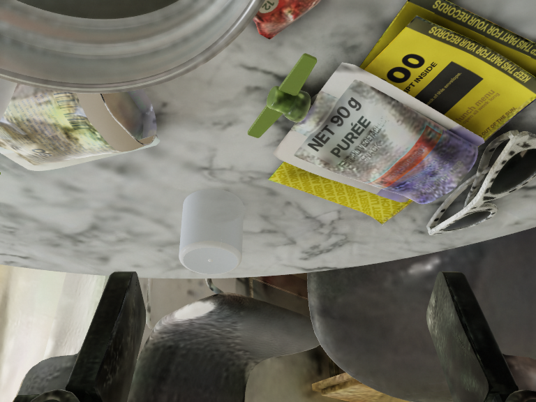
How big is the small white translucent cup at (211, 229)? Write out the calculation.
True size ≈ 6.4 cm
Opposite edges: (209, 274), (213, 188)
Size in the image = sqrt((213 - 209)^2 + (274 - 188)^2) = 86 px
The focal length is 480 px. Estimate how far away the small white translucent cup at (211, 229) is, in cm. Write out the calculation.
Distance = focal length * true size / size in the image = 480 * 6.4 / 86 = 35.7 cm
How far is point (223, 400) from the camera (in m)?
1.473
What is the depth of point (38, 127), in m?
0.260
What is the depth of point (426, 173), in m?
0.299
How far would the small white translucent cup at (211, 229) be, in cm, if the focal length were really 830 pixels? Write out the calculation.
Distance = focal length * true size / size in the image = 830 * 6.4 / 86 = 61.8 cm
